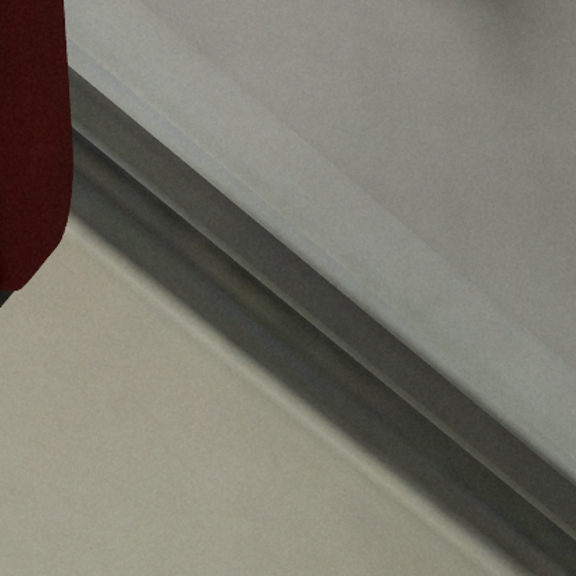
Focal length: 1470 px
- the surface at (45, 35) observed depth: 5.9in
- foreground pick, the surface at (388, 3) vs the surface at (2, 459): The surface at (388, 3)
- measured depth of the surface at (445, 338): 9.3in
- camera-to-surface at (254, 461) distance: 10.7in
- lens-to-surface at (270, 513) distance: 10.8in
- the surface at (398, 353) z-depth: 9.2in
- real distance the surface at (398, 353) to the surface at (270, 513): 2.2in
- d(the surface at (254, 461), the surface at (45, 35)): 5.3in
